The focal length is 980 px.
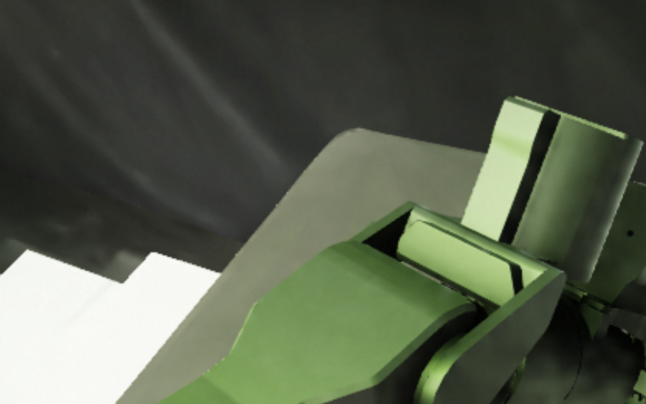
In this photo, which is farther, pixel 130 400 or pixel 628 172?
pixel 130 400

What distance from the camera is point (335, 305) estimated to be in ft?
1.099

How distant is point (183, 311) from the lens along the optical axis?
1205 millimetres

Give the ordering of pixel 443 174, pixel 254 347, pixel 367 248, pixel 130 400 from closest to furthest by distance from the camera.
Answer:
pixel 254 347
pixel 367 248
pixel 130 400
pixel 443 174

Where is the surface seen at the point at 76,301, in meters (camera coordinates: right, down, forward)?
(-0.324, 0.130, 1.337)

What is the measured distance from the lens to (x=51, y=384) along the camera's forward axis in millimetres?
1178

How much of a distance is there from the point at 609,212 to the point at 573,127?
0.128 feet

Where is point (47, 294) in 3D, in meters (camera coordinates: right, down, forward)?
(-0.370, 0.124, 1.362)

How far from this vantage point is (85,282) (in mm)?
1359

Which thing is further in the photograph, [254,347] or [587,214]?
[587,214]

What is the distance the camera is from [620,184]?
1.237 ft

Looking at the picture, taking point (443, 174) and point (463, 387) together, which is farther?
point (443, 174)

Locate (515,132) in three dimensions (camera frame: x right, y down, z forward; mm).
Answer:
(72, -26, 365)

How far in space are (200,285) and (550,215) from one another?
0.898m

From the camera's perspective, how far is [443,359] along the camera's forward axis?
12.65 inches

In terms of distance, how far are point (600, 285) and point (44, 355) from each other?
3.212 feet

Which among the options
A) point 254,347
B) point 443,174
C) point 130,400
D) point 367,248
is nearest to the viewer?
point 254,347

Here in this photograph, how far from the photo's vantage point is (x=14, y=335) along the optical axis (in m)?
1.321

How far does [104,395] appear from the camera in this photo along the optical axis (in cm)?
114.3

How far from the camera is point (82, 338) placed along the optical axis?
1.221 metres

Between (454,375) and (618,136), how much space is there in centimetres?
11.6

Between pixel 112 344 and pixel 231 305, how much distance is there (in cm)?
34.1

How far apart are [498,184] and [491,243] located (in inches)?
0.88
